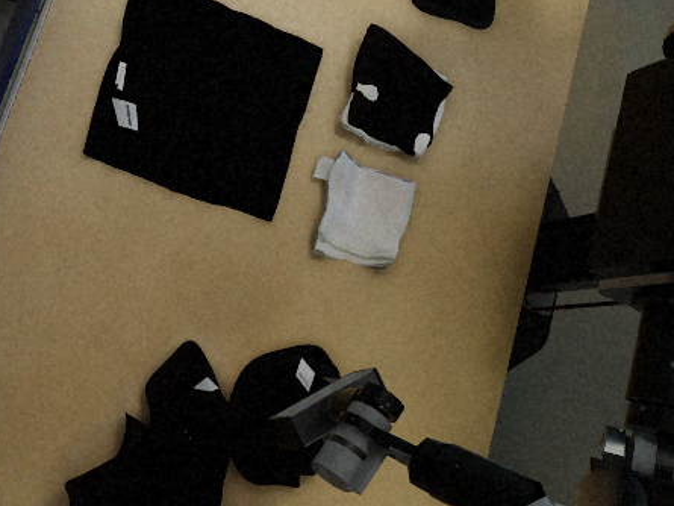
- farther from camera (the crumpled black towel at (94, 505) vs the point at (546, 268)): The point at (546, 268)
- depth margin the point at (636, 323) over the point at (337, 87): 3.7 ft
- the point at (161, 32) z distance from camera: 5.1 ft
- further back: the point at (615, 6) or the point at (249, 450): The point at (615, 6)
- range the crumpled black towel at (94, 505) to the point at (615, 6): 7.0 ft
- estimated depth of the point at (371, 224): 5.4 ft
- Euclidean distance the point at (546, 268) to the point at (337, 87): 2.4 ft
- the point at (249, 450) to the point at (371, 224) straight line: 1.3 ft
